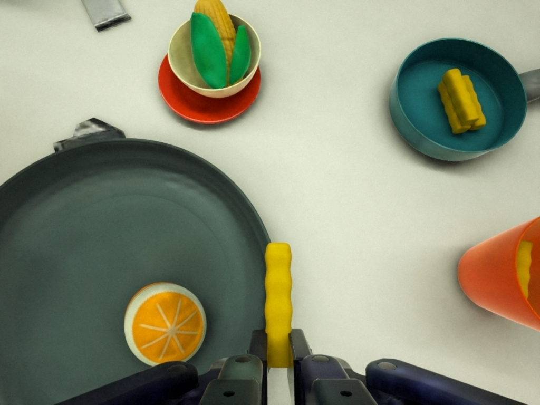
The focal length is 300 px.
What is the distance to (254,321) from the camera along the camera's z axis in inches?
9.26

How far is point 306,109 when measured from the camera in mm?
290

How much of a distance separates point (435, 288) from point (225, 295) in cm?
17.4

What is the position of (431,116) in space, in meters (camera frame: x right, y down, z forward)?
(0.154, -0.082, 0.286)

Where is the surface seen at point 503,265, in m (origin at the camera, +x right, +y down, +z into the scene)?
(0.145, 0.039, 0.186)

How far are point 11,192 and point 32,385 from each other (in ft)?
0.484

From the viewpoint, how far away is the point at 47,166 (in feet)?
0.786

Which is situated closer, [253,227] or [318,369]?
[318,369]

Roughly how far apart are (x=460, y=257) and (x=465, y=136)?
0.113 metres

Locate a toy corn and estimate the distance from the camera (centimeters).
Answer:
(217, 69), 25.3 centimeters

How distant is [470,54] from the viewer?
28.8cm

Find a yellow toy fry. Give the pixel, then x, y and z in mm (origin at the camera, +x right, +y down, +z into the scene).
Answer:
[277,280], at (3, 35, 133)

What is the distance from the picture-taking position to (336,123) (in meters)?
0.287

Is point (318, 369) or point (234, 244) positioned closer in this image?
point (318, 369)

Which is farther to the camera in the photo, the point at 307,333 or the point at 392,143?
the point at 392,143

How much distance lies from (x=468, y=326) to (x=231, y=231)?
0.208 meters

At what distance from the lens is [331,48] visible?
1.008ft

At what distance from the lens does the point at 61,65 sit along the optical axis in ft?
0.990

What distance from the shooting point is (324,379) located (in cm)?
6.9
